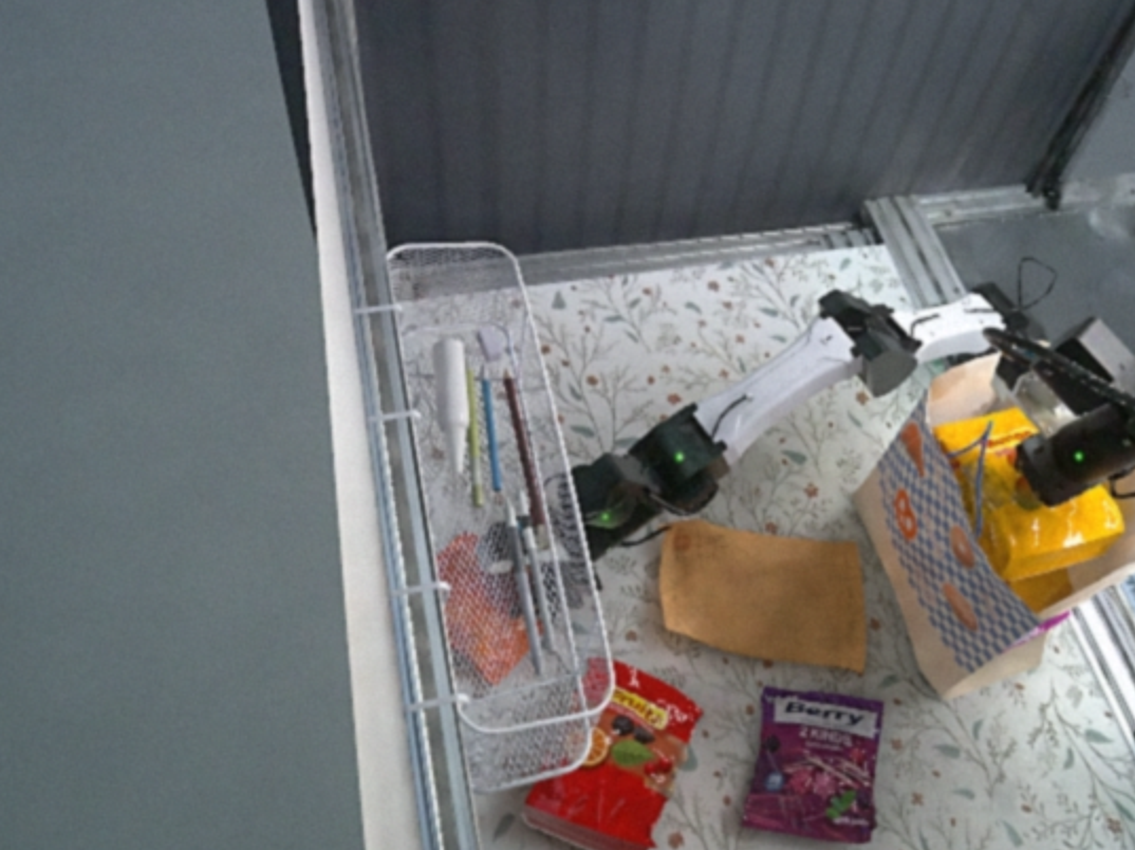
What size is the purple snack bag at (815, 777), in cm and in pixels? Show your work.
Real span: about 15.1 cm
Opposite edges: (806, 837), (830, 693)
Span in the image = sqrt((830 - 806)^2 + (837 - 693)^2) = 146 px
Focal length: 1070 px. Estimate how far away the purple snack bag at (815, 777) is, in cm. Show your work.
Depth = focal length * real span / span in the image = 1070 * 15.1 / 146 = 110.7 cm
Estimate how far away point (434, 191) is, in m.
1.35
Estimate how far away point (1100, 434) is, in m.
0.92
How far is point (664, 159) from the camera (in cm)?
141.6
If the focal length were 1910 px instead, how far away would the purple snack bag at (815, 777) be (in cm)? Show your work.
Depth = focal length * real span / span in the image = 1910 * 15.1 / 146 = 197.5 cm
